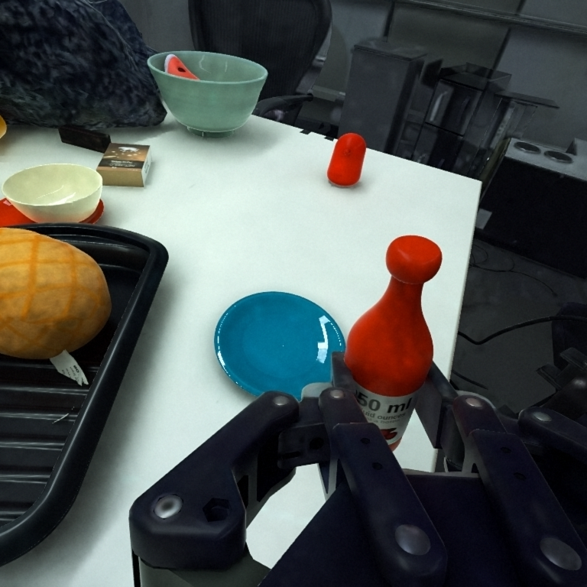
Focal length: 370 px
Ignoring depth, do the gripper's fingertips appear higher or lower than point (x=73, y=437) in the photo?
Higher
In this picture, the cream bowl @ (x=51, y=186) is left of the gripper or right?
Left
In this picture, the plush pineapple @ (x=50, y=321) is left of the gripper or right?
Left
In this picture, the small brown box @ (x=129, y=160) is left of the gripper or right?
Left
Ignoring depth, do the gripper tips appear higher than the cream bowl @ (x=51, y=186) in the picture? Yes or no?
No
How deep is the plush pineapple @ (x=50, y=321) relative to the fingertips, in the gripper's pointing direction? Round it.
About 4 centimeters
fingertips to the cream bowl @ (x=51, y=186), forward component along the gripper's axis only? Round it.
About 22 centimeters
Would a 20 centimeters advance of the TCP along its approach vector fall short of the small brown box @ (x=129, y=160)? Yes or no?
Yes
